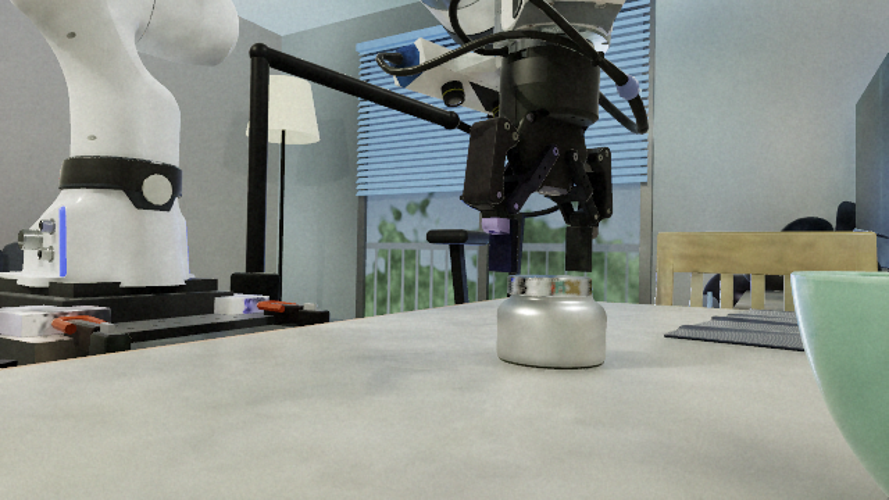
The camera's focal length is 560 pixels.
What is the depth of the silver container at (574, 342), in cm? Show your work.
Real size ≈ 7.7 cm
Edge pixels: (497, 331), (605, 333)
Size in the image = √((605 - 497)² + (333 - 331)²) = 108 px
Distance = focal length × real size / size in the image = 560 × 7.7 / 108 = 39.9 cm
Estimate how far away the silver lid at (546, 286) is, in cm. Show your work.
Real size ≈ 6.1 cm
Edge pixels: (507, 286), (591, 286)
Size in the image = 591 - 507 = 84 px
Distance = focal length × real size / size in the image = 560 × 6.1 / 84 = 40.7 cm
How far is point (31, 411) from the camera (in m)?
0.263
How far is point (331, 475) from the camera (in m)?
0.194
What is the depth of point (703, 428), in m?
0.257
